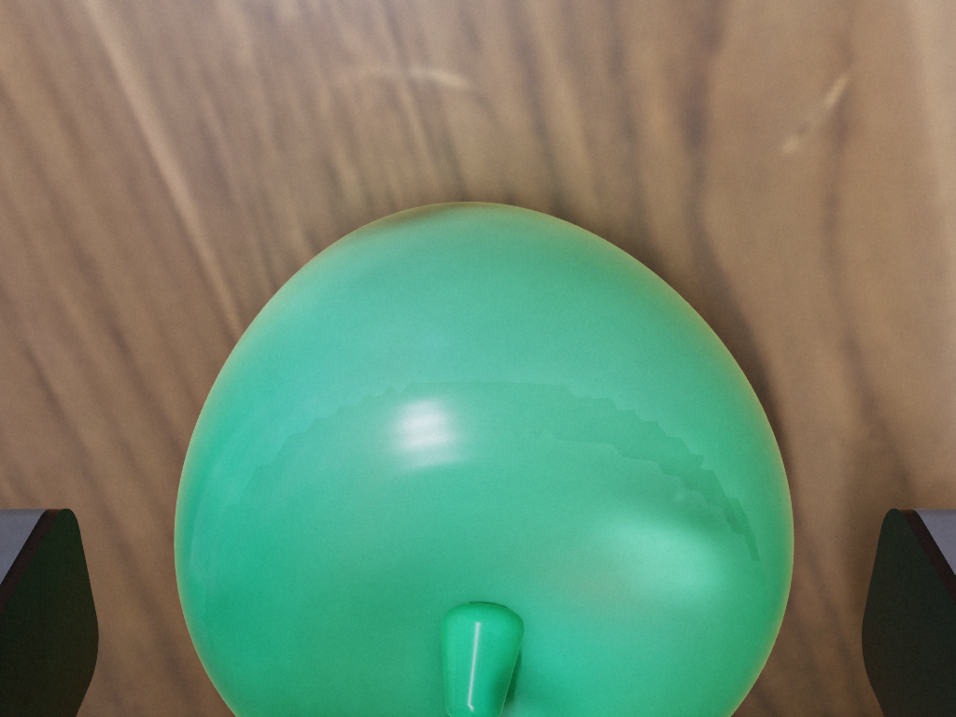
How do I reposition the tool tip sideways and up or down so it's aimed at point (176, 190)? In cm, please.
The alignment correction needed for point (176, 190) in the gripper's own frame is 4.4 cm left and 2.4 cm up.
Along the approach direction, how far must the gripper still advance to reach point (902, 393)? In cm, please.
Along where the gripper points, the separation between its tips and point (902, 393) is 5.2 cm.
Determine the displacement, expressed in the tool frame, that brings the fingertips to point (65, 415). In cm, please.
The fingertips will meet point (65, 415) after a gripper-frame move of 6.6 cm left, 1.3 cm down and 5.2 cm forward.
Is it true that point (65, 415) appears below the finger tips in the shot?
No.
